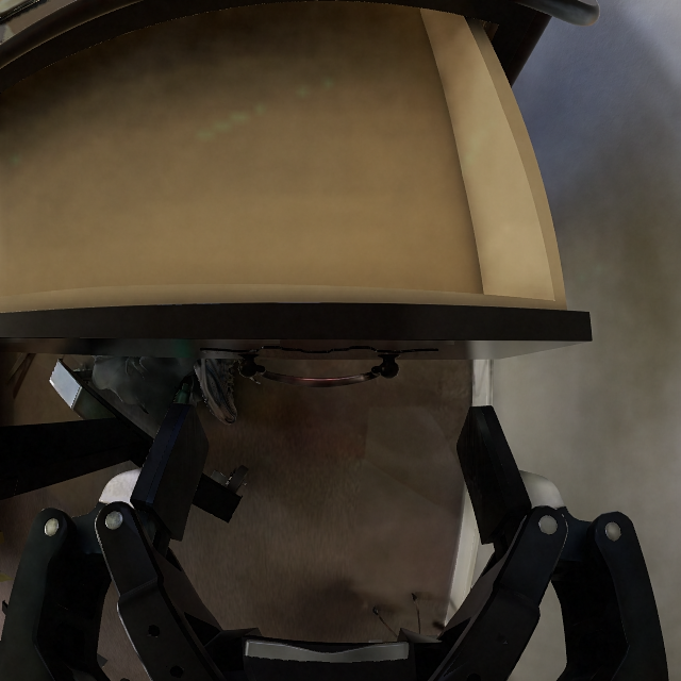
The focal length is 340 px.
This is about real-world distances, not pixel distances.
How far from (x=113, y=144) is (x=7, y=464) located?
17.06 inches

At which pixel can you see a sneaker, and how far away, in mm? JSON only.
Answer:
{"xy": [213, 383], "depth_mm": 735}

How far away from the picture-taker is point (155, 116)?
20.0 cm

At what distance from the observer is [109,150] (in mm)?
195

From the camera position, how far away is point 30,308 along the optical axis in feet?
0.368

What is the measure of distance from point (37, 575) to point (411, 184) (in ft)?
0.791

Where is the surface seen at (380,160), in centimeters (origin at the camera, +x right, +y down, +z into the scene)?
(2.5, -11.4, 19.7)

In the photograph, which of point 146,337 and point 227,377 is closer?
point 146,337

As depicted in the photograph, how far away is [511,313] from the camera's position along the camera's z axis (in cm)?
11.0

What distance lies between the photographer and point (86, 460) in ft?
1.553

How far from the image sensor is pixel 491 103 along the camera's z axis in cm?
14.2

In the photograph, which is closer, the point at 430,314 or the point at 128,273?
the point at 430,314

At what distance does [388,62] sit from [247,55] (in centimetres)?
11.7

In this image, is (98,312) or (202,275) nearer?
(98,312)

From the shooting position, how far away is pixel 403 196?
7.62 inches

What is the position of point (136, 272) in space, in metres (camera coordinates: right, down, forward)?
(-0.125, -0.041, 0.183)

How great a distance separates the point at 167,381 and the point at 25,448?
44.2cm

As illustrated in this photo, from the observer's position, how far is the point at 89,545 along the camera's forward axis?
58 millimetres
